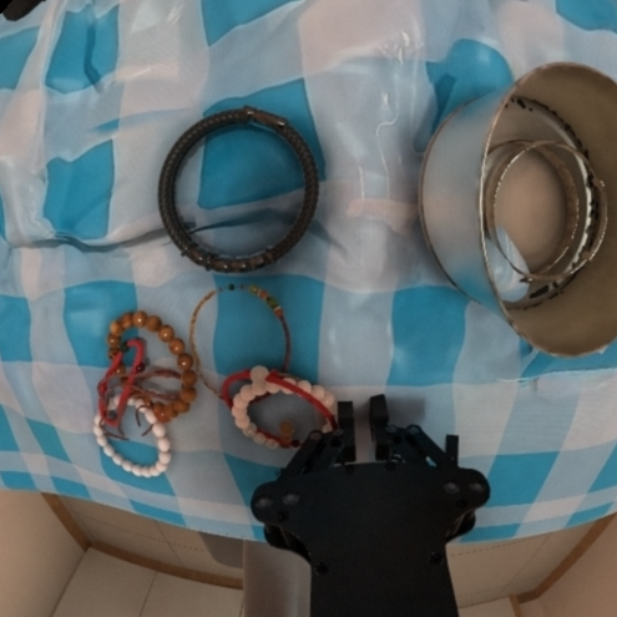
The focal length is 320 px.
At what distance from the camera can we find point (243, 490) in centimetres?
18.6

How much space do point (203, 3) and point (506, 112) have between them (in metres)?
0.172

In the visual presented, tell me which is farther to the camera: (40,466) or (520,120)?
(40,466)

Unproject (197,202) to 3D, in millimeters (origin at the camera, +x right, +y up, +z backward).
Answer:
(-54, 51, -143)

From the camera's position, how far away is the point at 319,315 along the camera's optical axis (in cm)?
14.9

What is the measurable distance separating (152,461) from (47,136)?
0.735 feet

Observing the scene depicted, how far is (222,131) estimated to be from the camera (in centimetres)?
13.9

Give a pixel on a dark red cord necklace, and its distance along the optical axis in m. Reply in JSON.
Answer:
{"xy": [146, 375], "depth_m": 0.170}

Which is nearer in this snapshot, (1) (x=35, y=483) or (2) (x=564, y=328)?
(2) (x=564, y=328)

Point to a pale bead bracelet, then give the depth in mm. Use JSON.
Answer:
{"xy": [238, 403], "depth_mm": 151}

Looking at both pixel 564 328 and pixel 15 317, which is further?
pixel 15 317

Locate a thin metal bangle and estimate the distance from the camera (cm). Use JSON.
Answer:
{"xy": [573, 215], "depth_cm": 10.5}

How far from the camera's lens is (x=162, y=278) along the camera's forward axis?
6.69 inches

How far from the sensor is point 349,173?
0.127m

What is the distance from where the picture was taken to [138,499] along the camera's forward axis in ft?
0.683

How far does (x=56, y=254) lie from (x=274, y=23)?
0.189 meters

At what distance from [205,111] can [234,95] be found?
1.8 cm

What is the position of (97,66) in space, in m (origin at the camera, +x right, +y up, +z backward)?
(-0.133, 0.150, -0.128)

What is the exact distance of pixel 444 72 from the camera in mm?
108

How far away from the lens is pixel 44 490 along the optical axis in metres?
0.215

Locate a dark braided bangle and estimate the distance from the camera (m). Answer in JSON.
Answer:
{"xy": [307, 208], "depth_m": 0.131}
